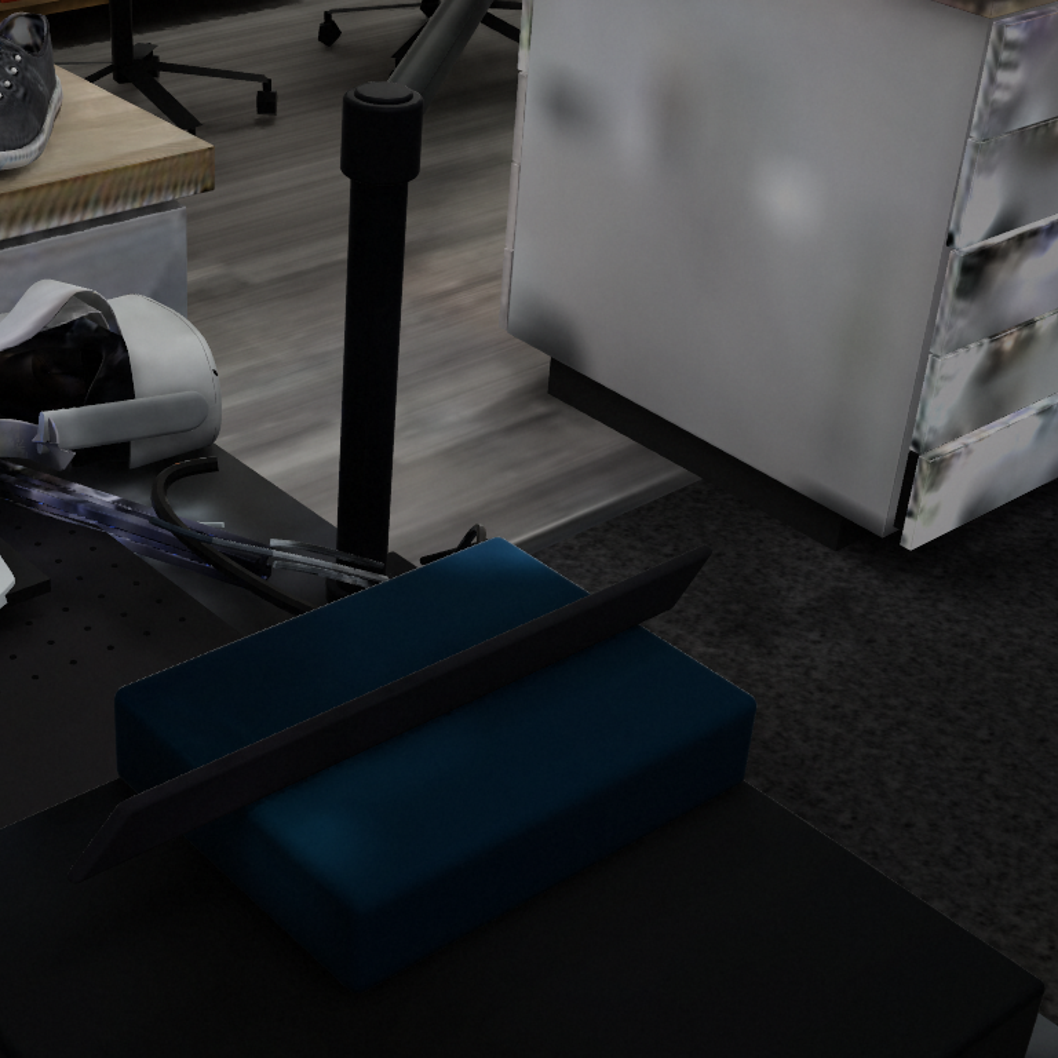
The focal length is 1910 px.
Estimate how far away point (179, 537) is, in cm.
112.8
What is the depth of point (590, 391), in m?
3.026
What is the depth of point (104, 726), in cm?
105.9
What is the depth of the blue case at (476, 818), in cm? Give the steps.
True size ~ 23.7 cm
Edges: (268, 915), (749, 693)
Size in pixels = sqrt((749 - 268)**2 + (915 - 693)**2) = 530 px
Depth = focal length * true size / size in pixels = 1910 * 23.7 / 530 = 85.4 cm
